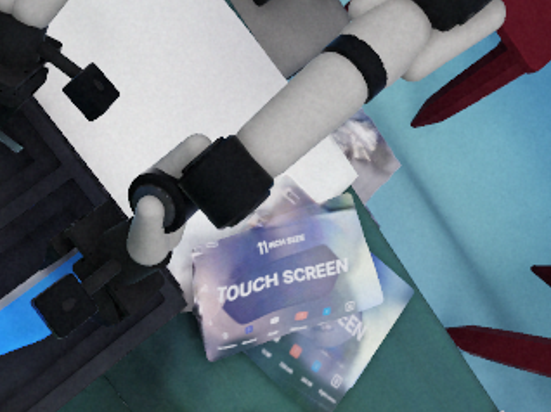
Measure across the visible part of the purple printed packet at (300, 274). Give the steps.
Real size ~ 24.8 cm
Endpoints: (248, 355), (351, 197)
Apparent size = sqrt((351 - 248)**2 + (355 - 197)**2) = 189 px
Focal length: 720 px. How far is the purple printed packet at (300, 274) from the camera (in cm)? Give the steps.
Depth = focal length * real size / apparent size = 720 * 24.8 / 189 = 94.5 cm
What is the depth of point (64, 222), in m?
0.804
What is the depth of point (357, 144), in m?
1.174
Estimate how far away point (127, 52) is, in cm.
89.6
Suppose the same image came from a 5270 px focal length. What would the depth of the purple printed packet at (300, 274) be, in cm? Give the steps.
Depth = focal length * real size / apparent size = 5270 * 24.8 / 189 = 691.5 cm
